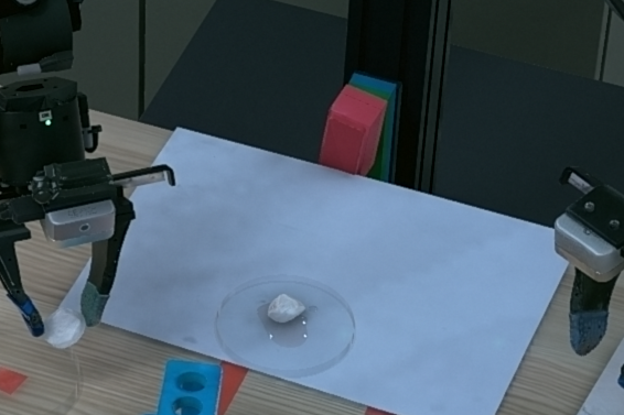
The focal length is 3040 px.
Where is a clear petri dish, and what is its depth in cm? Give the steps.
Pixel: (311, 334)
Edge pixels: (213, 326), (356, 326)
Size in pixels = 356 - 213 = 143 px
Actual size ≈ 9.4 cm
Depth = focal length * actual size / size in pixels = 3040 * 9.4 / 143 = 199.8 cm
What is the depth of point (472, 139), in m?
2.513
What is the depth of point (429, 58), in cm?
213.8
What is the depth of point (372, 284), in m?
2.058
